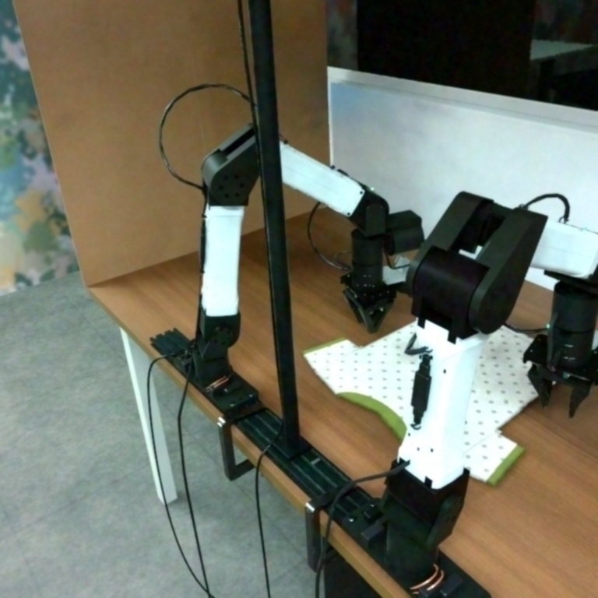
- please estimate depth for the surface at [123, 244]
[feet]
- 5.0 feet.
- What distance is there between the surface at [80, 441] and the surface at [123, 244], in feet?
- 3.0 feet.
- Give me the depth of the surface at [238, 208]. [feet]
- 3.1 feet.
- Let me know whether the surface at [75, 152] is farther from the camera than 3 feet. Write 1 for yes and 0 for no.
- 1
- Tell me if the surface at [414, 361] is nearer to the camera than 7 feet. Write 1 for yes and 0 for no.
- 1
